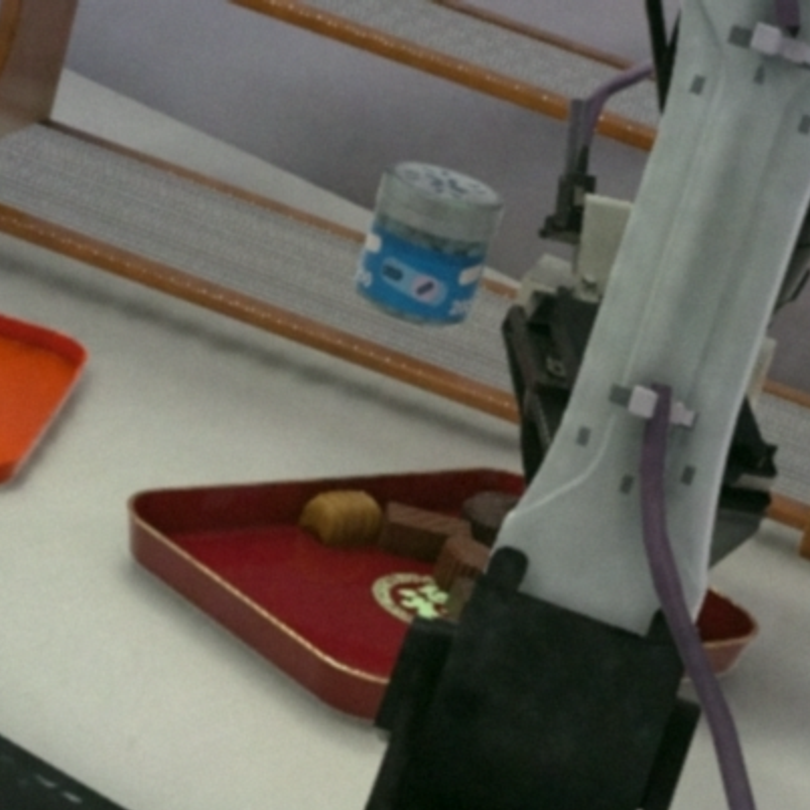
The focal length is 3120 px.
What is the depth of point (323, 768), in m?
1.116
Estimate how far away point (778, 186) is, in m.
0.860
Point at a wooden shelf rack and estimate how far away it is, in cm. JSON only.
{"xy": [170, 220], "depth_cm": 157.6}
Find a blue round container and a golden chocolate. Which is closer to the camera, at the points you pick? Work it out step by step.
Blue round container: at (410, 264), depth ≈ 152.7 cm
Golden chocolate: at (349, 524), depth ≈ 130.1 cm
Comparison: 130.1 < 152.7
Closer: golden chocolate
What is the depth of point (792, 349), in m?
1.678
